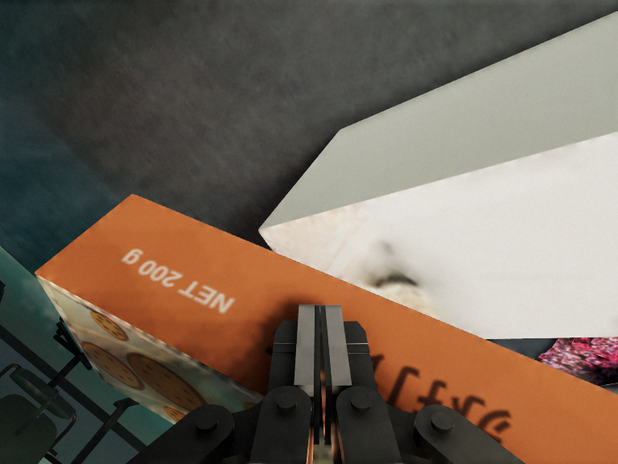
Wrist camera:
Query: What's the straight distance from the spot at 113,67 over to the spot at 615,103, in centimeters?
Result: roughly 35.5 centimeters
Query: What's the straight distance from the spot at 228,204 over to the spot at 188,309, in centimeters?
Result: roughly 26.0 centimeters
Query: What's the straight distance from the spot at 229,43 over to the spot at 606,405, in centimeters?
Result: roughly 28.2 centimeters
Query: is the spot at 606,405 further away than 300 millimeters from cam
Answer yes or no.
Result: no
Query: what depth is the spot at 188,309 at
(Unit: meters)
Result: roughly 0.172 meters
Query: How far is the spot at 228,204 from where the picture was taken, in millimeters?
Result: roughly 425 millimeters
